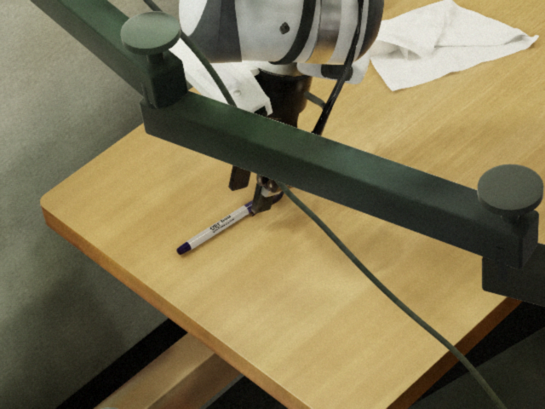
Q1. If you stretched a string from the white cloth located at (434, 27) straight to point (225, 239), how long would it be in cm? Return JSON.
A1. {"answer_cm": 39}

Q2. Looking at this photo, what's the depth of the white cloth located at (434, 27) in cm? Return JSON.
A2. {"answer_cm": 179}

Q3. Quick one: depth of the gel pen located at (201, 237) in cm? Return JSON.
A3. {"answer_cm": 160}

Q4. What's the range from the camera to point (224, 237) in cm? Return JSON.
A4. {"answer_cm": 161}

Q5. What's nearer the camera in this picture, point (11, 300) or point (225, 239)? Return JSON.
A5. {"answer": "point (225, 239)"}

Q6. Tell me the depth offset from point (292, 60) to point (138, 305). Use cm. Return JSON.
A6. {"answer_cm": 68}

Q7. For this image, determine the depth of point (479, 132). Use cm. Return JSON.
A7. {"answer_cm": 169}

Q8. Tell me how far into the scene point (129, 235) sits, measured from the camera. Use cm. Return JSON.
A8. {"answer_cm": 163}

